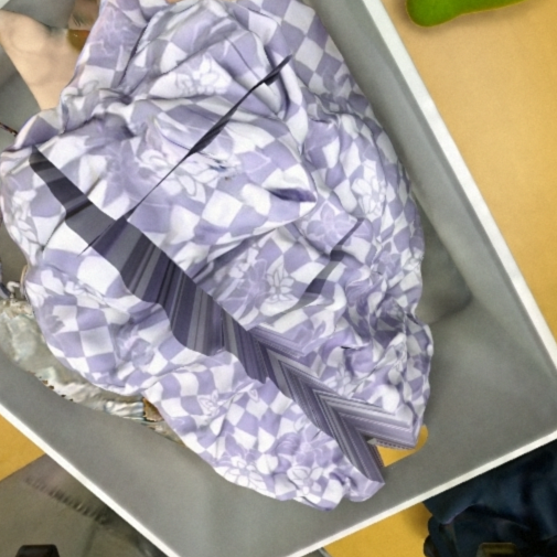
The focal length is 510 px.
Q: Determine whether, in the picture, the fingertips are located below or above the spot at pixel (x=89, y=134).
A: below
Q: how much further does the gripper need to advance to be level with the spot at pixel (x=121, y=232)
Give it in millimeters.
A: 193 millimeters
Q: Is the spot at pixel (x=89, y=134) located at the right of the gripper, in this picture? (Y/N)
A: N
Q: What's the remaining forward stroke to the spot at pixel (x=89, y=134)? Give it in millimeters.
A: 173 millimeters
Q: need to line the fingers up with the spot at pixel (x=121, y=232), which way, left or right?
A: left
